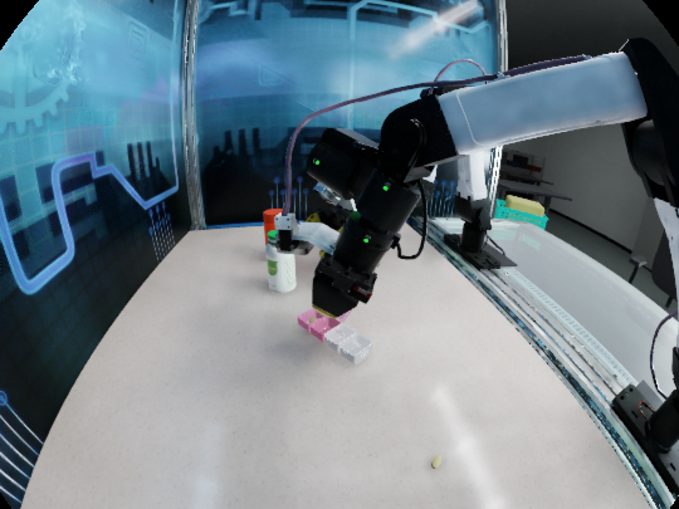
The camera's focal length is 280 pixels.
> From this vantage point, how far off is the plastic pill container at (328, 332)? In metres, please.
0.361 m.
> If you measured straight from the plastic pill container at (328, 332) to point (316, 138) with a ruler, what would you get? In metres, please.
0.648 m.
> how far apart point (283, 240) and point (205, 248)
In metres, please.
0.462 m.
